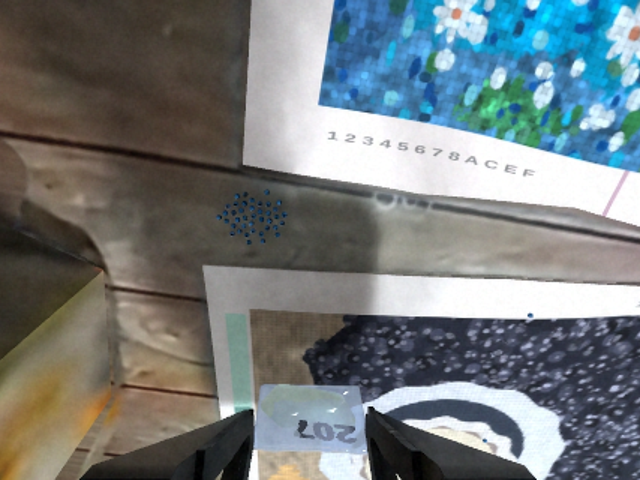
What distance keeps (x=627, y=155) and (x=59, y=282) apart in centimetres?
24.7

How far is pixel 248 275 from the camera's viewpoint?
0.523ft

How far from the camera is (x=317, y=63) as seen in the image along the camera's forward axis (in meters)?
0.121

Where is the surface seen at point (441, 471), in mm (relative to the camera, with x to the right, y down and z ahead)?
(27, 53, 74)

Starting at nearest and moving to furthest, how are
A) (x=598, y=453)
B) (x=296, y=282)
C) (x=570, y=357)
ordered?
1. (x=296, y=282)
2. (x=570, y=357)
3. (x=598, y=453)

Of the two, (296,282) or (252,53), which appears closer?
(252,53)

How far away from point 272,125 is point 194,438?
112 mm

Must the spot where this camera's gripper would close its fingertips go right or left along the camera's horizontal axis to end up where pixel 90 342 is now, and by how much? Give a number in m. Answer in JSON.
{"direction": "left", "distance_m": 0.111}

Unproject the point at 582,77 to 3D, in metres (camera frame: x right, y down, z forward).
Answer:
(0.097, -0.060, 0.123)

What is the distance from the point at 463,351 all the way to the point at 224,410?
0.147m

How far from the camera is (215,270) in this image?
158mm

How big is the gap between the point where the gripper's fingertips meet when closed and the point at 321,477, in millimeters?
121

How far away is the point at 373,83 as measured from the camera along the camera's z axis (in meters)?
0.124

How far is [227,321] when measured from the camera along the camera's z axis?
0.564ft

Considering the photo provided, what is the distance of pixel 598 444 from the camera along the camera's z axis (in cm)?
21.3

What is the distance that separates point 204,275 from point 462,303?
131 mm

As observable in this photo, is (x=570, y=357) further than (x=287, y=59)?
Yes

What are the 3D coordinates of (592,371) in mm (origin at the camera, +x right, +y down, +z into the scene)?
(153, 74, 186)

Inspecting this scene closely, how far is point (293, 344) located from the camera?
0.178 metres

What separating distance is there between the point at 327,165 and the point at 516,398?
0.179 meters

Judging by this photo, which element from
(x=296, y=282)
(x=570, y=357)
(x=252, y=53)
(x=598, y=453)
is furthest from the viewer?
(x=598, y=453)

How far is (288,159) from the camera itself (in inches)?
5.24

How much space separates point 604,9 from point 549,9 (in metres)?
0.019

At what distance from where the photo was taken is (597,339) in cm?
17.6

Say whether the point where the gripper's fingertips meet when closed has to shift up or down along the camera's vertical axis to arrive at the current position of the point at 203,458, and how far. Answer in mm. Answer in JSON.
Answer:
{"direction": "up", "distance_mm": 25}

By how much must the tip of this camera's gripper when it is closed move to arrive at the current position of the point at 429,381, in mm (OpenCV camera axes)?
(68, 0, 44)
